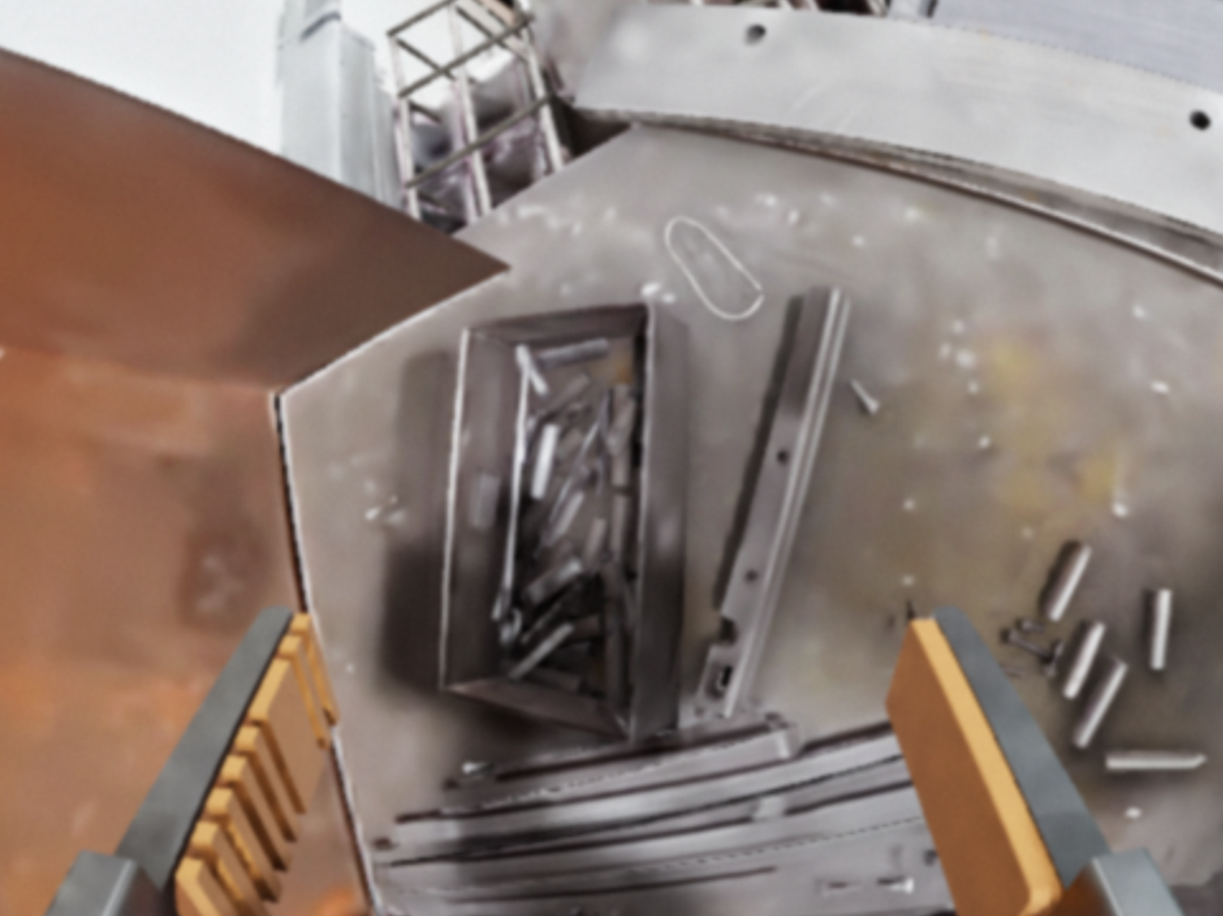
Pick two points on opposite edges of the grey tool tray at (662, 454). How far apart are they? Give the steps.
Actual size: about 18.0 cm
Edge pixels: (558, 724), (575, 308)
Size in the image = sqrt((575 - 558)^2 + (724 - 308)^2) = 416 px
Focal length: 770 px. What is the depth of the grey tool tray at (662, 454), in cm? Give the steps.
Distance = focal length * actual size / size in the image = 770 * 18.0 / 416 = 33.3 cm
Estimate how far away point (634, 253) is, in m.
0.355
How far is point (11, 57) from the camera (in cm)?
14.9
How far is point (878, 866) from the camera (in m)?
0.288
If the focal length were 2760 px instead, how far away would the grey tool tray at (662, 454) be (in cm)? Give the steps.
Distance = focal length * actual size / size in the image = 2760 * 18.0 / 416 = 119.4 cm
